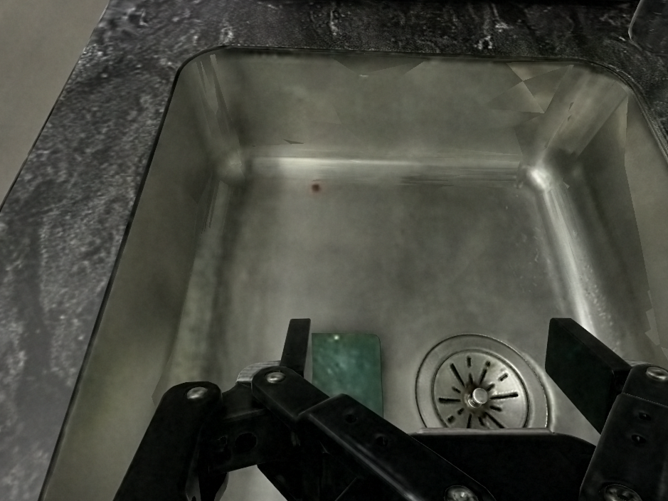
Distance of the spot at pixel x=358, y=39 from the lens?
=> 39.6 centimetres
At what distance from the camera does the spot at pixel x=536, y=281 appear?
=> 43.4 centimetres
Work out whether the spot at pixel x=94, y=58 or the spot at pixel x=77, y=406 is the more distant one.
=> the spot at pixel x=94, y=58
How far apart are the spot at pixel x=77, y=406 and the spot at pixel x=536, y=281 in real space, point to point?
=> 39.8 centimetres
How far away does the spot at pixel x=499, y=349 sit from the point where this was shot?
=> 40.4 centimetres
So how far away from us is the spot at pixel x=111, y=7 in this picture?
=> 41.2 centimetres
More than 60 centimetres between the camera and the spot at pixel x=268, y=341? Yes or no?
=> no
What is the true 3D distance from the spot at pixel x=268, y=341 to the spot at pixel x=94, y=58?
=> 28.5 centimetres
